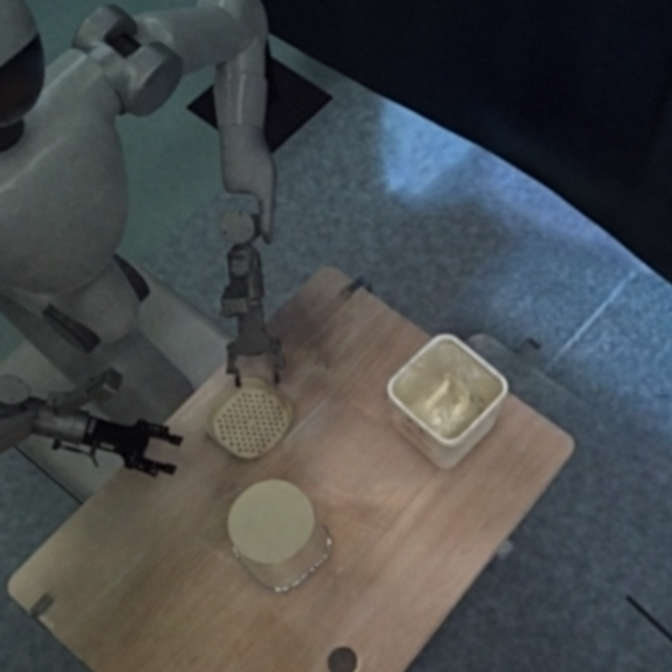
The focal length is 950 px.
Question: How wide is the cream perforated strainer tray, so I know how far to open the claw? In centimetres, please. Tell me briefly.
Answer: Around 14 centimetres, I'd say.

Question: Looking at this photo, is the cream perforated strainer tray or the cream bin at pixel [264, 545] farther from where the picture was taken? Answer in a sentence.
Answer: The cream perforated strainer tray is deeper.

